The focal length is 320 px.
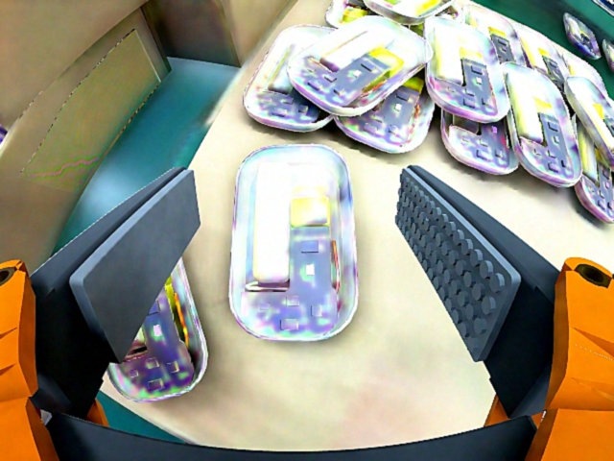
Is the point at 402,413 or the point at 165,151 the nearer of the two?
the point at 402,413

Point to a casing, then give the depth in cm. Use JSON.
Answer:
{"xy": [276, 294], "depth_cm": 12.2}

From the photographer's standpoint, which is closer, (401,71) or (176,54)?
(401,71)

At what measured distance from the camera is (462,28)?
0.546 feet

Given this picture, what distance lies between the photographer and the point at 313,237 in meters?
0.130

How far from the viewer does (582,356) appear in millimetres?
20

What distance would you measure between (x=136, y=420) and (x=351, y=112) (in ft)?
0.583

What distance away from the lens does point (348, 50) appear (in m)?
0.150

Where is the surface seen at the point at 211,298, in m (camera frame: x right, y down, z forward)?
(-0.042, 0.030, 0.133)

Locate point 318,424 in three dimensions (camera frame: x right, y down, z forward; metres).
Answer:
(0.005, 0.082, 0.116)

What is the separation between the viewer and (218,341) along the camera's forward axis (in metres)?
0.127

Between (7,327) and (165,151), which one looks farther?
(165,151)

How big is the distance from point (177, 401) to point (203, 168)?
114mm

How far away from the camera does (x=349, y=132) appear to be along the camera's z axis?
0.148 m

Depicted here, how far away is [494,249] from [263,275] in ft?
0.304

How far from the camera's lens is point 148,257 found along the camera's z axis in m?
0.065

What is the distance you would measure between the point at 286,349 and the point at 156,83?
0.176m

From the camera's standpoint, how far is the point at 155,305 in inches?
4.63
